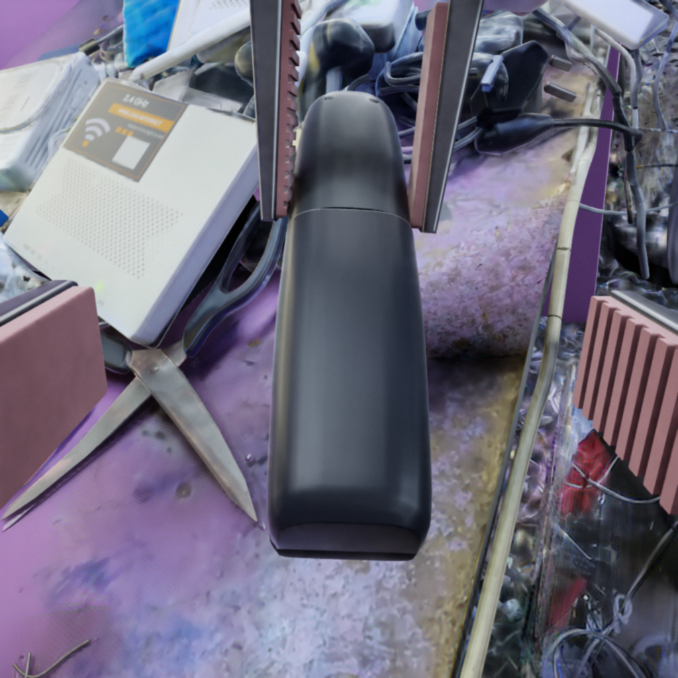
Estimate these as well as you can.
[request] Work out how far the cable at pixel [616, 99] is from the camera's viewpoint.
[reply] 14.3 inches.
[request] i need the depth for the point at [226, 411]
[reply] 12.0 inches.
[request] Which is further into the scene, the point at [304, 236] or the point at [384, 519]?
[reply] The point at [304, 236].
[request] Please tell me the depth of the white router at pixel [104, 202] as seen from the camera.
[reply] 13.8 inches.
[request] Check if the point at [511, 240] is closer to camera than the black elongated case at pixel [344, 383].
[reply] No.
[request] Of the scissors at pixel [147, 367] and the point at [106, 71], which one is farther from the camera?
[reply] The point at [106, 71].
